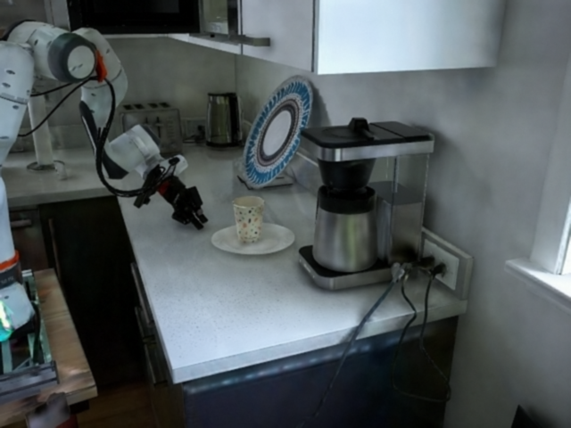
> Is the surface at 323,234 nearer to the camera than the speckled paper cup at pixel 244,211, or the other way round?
The surface at 323,234
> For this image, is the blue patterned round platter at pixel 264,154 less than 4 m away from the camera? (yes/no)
Yes
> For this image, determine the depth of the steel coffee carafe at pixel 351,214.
Around 1.15 m
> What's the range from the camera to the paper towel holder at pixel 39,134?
Around 2.05 m
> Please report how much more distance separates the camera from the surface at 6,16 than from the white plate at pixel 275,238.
Around 0.69 m
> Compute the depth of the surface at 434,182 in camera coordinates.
Around 1.21 m
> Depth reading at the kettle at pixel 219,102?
Around 2.30 m
